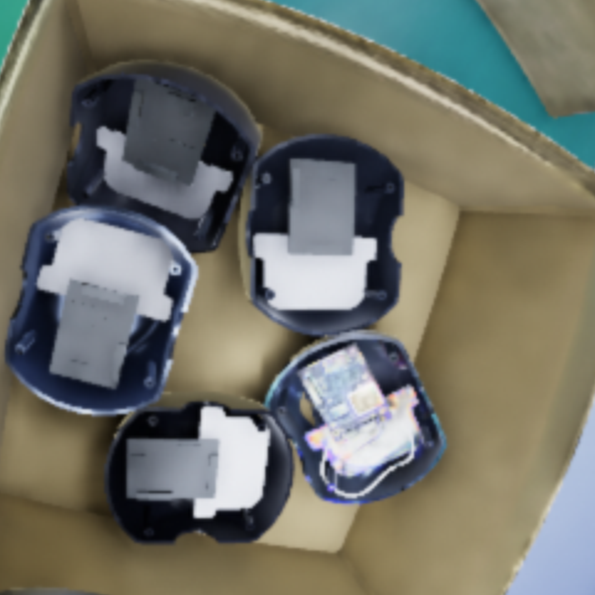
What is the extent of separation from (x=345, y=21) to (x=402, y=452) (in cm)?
28.8

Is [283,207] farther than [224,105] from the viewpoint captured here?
Yes

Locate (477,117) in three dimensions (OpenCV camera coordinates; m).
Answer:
(0.074, -0.074, 0.198)

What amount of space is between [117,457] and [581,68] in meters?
0.407

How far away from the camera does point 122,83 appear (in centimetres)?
24.5

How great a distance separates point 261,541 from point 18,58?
0.336 m

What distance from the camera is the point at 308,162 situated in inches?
11.48

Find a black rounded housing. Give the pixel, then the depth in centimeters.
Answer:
[293,261], 30.4 centimeters

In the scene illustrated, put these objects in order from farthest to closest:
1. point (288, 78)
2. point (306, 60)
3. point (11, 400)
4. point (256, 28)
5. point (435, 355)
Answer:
point (435, 355)
point (11, 400)
point (288, 78)
point (306, 60)
point (256, 28)

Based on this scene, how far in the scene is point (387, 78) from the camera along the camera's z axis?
19.0cm

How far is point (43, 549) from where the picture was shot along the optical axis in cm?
25.1

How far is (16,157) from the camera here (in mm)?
174

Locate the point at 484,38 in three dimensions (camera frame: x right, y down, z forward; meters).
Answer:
(0.148, -0.200, 0.357)

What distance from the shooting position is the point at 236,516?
1.043 feet

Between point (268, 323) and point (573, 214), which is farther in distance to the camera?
point (268, 323)

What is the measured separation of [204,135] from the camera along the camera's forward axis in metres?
0.238

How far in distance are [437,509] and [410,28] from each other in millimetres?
322

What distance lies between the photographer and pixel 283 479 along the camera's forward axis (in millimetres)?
306
